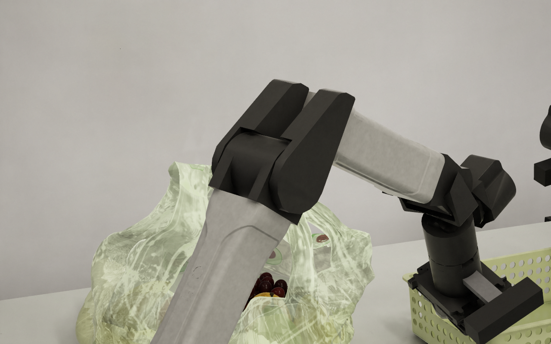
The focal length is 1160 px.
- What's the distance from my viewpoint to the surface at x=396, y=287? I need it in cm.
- approximately 171 cm
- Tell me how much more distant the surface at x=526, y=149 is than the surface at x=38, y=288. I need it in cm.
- approximately 27 cm
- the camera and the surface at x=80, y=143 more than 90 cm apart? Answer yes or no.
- yes
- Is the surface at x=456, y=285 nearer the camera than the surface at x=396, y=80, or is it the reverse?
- the surface at x=456, y=285
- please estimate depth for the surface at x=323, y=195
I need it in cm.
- approximately 186 cm
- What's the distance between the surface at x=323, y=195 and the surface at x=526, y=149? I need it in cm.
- approximately 38 cm
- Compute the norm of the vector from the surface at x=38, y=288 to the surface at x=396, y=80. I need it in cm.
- approximately 65 cm
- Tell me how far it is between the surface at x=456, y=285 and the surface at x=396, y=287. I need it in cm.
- approximately 39 cm
